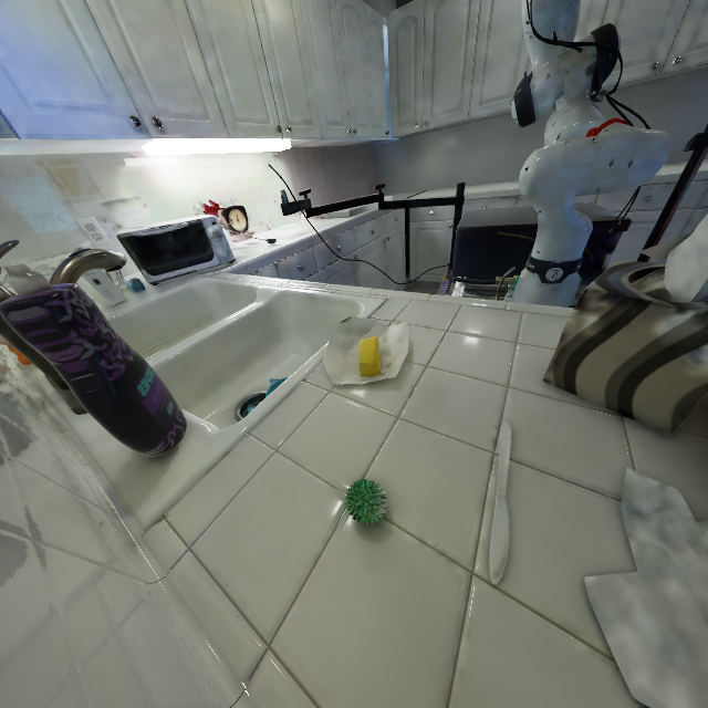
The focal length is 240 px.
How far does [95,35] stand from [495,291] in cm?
162.8

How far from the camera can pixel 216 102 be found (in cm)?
115.0

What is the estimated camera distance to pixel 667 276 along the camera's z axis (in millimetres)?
236

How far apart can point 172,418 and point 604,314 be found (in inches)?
20.19

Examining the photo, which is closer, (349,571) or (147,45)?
(349,571)

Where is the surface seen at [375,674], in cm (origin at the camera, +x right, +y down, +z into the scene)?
(1.4, 20.5, 15.7)

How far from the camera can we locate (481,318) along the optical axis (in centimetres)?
47.6

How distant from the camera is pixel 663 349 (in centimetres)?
22.4

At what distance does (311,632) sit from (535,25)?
3.884 ft

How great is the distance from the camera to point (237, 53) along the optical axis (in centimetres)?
117.7

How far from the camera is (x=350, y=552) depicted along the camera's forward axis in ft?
0.686

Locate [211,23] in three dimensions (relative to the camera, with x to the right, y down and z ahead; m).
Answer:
(-0.624, -1.449, 1.072)

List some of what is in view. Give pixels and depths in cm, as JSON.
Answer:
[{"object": "green spiky ball", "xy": [363, 506], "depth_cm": 20.9}, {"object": "cupboard door", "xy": [301, 122], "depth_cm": 155.7}, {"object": "striped tissue box", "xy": [659, 337], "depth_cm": 22.2}, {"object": "white toaster oven", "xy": [198, 233], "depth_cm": 101.9}, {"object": "dish soap bottle", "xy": [138, 410], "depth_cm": 27.1}]

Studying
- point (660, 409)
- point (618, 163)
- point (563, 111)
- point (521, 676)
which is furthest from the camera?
point (563, 111)

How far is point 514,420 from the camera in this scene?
288 mm

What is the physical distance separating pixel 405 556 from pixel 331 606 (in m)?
0.066

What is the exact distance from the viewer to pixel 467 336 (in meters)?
0.433

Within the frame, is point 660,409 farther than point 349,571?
Yes
